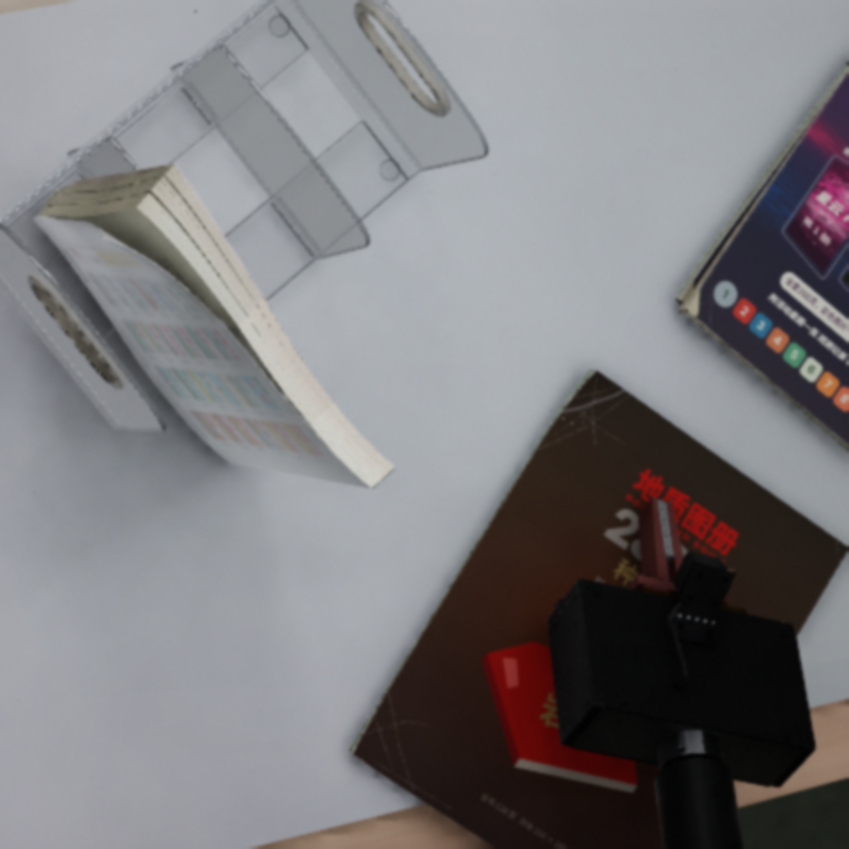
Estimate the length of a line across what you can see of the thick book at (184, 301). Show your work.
True span: about 19.5 cm
Edge pixels: (93, 177), (315, 479)
Span in the image = sqrt((315 - 93)^2 + (479 - 177)^2) = 375 px
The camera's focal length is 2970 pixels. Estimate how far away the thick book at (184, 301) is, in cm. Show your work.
Depth = focal length * true span / span in the image = 2970 * 19.5 / 375 = 154.4 cm
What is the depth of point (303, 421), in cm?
144.9
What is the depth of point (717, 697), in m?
1.667
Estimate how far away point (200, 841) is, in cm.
171.5
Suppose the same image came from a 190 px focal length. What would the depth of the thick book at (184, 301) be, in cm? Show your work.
Depth = focal length * true span / span in the image = 190 * 19.5 / 375 = 9.9 cm
